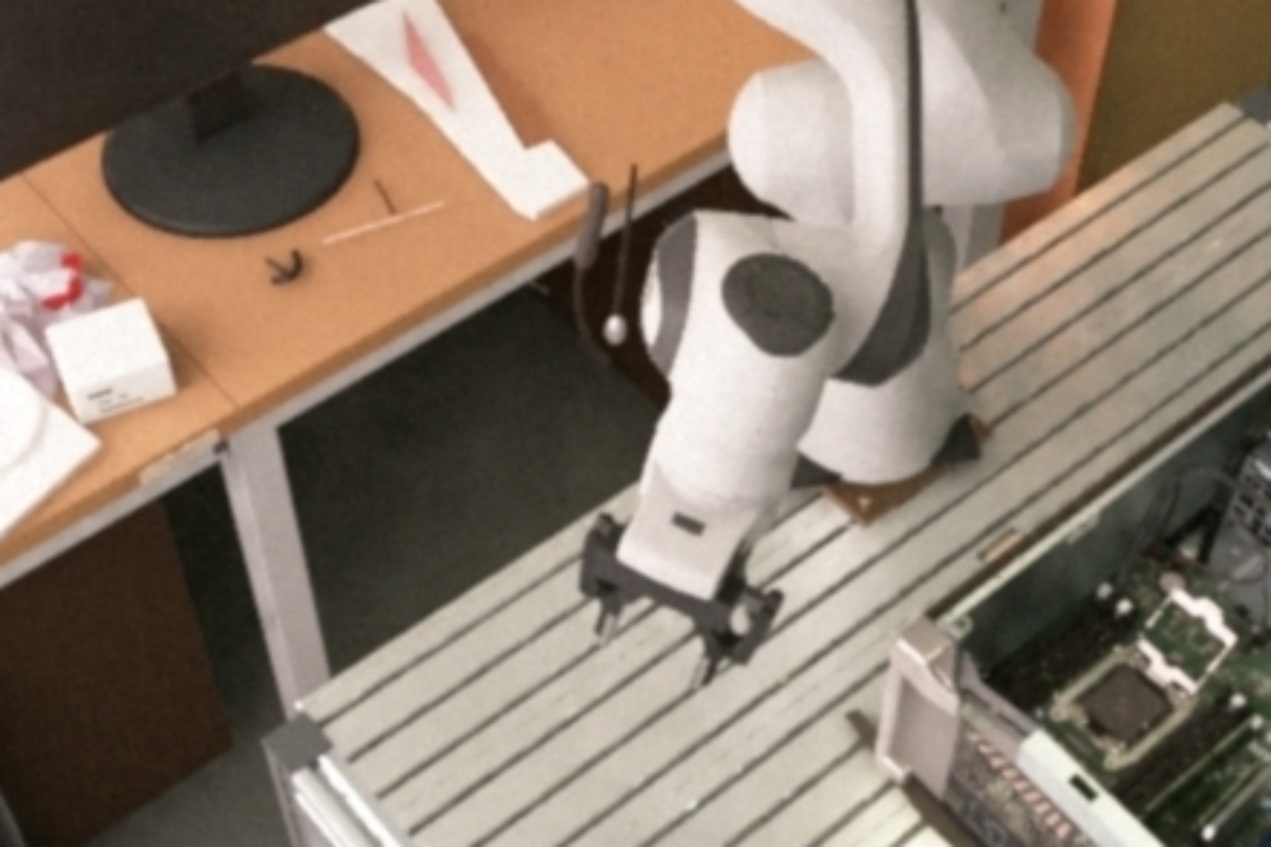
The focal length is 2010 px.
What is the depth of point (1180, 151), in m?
2.01
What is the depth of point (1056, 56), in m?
2.71
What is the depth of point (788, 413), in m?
1.17
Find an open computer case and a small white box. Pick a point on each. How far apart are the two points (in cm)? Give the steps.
Open computer case: at (1070, 721), depth ≈ 154.3 cm
Small white box: at (119, 361), depth ≈ 183.0 cm
Gap in the image plane ≈ 86.4 cm
Depth gap = 183.0 − 154.3 = 28.7 cm
Distance = √(gap in the image plane² + depth gap²) = √(86.4² + 28.7²) = 91.0 cm
